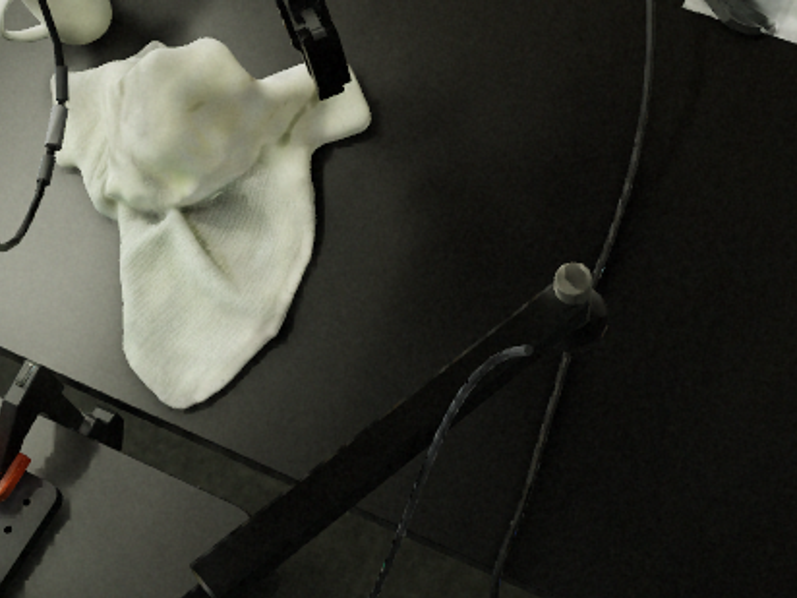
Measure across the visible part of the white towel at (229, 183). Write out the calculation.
Real span ≈ 23.8 cm
Opposite edges: (181, 46), (280, 325)
Span in pixels = √((280 - 181)² + (325 - 46)²) = 296 px
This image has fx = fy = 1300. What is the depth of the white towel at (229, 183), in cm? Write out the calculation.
Distance = focal length × real span / span in pixels = 1300 × 23.8 / 296 = 104.5 cm
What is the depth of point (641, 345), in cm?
104.7
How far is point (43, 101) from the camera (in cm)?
116.6
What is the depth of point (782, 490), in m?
0.995
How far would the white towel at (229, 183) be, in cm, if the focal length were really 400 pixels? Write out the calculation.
Distance = focal length × real span / span in pixels = 400 × 23.8 / 296 = 32.2 cm
